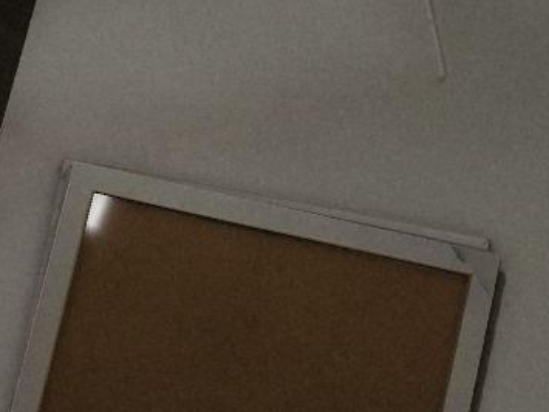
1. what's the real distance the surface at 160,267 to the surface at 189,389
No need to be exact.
0.1m
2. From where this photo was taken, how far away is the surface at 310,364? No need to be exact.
2.1m
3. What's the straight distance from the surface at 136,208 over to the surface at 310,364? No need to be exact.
0.2m
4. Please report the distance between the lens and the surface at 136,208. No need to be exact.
2.1m
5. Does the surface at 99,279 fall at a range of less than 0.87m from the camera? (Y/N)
N
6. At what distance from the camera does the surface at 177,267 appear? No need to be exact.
2.1m
